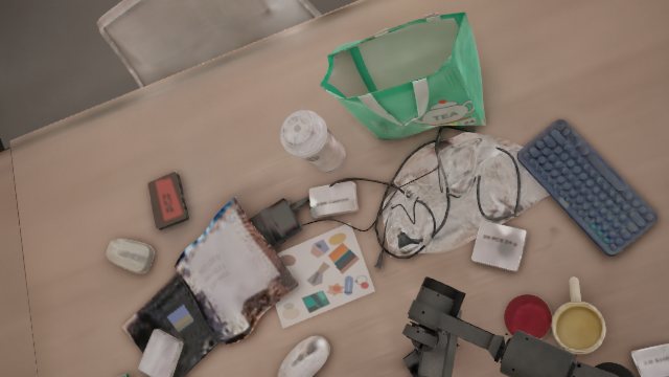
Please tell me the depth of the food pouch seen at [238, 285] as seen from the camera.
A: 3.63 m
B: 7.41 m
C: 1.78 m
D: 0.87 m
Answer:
C: 1.78 m
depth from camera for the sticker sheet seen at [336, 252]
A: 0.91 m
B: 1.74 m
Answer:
B: 1.74 m
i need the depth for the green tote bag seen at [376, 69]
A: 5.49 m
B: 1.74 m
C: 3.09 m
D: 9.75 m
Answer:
B: 1.74 m
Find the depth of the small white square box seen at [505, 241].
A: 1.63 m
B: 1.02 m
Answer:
A: 1.63 m
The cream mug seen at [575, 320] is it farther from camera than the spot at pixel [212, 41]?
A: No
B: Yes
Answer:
A: No
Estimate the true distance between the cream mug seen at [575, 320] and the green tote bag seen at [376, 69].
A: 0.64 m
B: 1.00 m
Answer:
A: 0.64 m
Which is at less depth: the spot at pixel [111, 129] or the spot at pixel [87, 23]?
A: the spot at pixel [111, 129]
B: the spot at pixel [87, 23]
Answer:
A: the spot at pixel [111, 129]
